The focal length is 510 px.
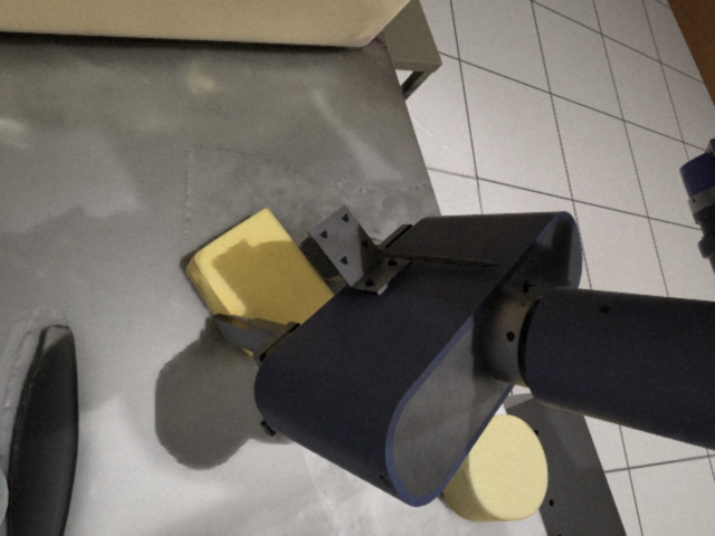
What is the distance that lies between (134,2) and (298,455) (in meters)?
0.30

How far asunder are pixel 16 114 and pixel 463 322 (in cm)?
28.9

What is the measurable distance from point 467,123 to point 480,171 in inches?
7.29

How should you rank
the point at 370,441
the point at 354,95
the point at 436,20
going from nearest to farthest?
the point at 370,441 → the point at 354,95 → the point at 436,20

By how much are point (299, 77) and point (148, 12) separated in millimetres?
125

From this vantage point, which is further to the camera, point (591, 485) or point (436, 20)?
point (436, 20)

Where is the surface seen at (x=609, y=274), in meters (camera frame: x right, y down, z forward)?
(0.958, 0.023, 1.958)

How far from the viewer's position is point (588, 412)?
0.18m

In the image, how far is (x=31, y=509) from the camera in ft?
0.81

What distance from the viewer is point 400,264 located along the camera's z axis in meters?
0.25

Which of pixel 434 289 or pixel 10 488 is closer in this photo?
pixel 434 289

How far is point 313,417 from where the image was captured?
196 mm

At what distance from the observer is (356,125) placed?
17.09 inches

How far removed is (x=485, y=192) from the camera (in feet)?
5.74

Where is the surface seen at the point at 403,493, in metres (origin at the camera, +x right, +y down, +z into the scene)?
(0.016, 0.077, 0.176)

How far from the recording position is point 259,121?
38.8 centimetres

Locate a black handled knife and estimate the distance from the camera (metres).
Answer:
(58,377), 0.268 metres

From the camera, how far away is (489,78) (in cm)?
195.3
